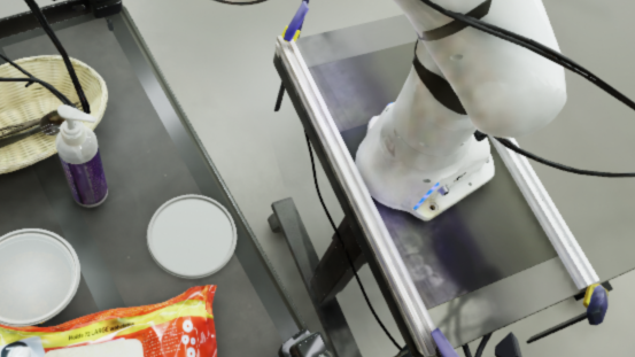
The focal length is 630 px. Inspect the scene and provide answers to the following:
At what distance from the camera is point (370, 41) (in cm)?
110.0

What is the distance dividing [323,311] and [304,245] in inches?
7.26

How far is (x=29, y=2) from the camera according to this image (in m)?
0.643

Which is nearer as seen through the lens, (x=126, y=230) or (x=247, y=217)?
(x=126, y=230)

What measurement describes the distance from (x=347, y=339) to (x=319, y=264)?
0.226 meters

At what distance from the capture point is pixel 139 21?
200.9 centimetres

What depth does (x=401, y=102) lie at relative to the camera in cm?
81.1

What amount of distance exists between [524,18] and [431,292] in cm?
45.1

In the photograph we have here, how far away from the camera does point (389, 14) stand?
87.97 inches

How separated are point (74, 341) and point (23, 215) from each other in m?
0.203

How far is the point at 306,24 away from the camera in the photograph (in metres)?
2.138

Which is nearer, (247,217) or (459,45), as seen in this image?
(459,45)

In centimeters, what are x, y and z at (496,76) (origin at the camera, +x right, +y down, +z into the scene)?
(17.1, -9.7, 60.1)

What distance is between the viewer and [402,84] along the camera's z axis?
3.513 ft

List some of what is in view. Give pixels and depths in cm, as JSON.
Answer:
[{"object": "round lid", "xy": [194, 253], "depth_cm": 85.2}, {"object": "dark utensil", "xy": [52, 129], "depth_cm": 88.3}, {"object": "fork", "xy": [24, 124], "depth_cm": 86.9}, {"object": "round plastic disc", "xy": [31, 280], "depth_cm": 75.3}, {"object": "service trolley", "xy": [304, 349], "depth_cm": 75.6}, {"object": "purple pump bottle", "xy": [88, 157], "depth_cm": 74.0}]

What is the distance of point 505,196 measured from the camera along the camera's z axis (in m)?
1.010

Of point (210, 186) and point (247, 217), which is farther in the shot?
point (247, 217)

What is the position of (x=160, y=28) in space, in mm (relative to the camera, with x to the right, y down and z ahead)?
(-506, -483, 2013)
